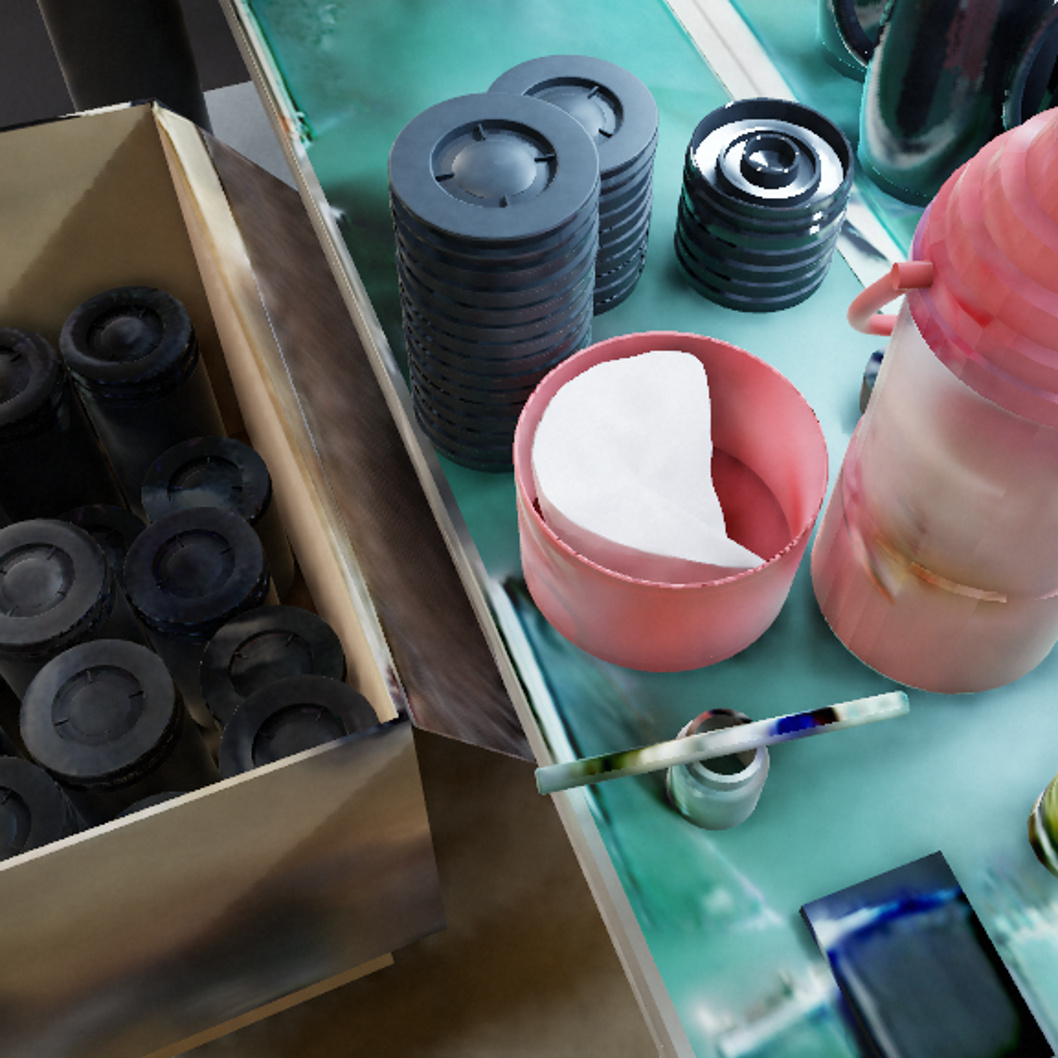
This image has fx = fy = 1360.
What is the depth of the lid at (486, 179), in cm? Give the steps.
True size ~ 11.0 cm
Opposite edges: (389, 179), (600, 179)
Apparent size = 600 - 389 = 211 px
Distance from the camera = focal length * true size / apparent size = 1360 * 11.0 / 211 = 70.9 cm
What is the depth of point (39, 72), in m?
2.084
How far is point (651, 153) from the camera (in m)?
0.852
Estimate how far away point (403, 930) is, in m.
1.120
